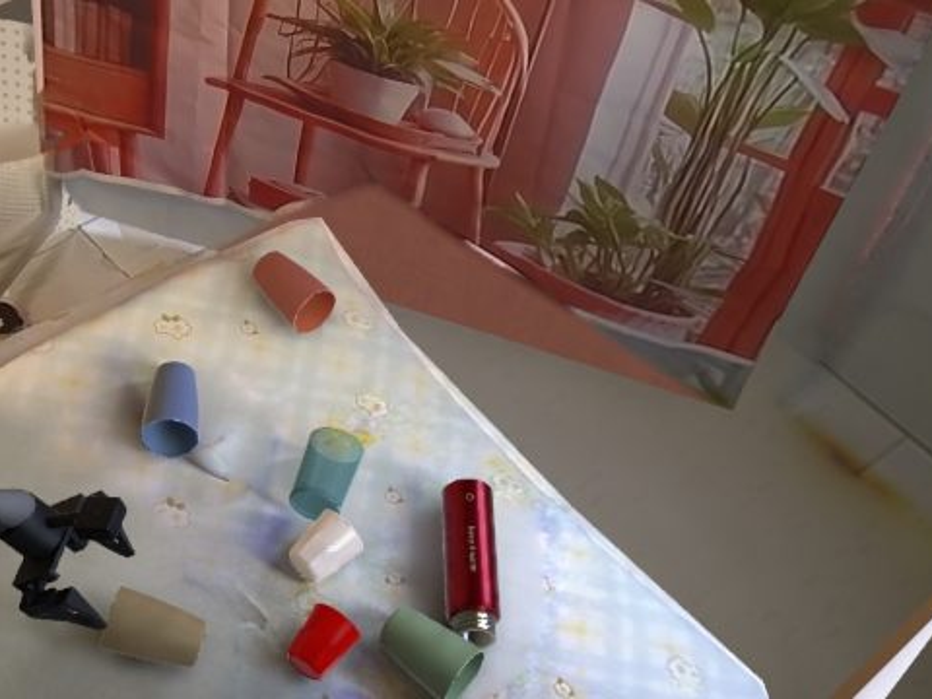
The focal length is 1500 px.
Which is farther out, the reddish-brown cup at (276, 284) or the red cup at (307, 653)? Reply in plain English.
the reddish-brown cup
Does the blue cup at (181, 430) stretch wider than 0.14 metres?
no
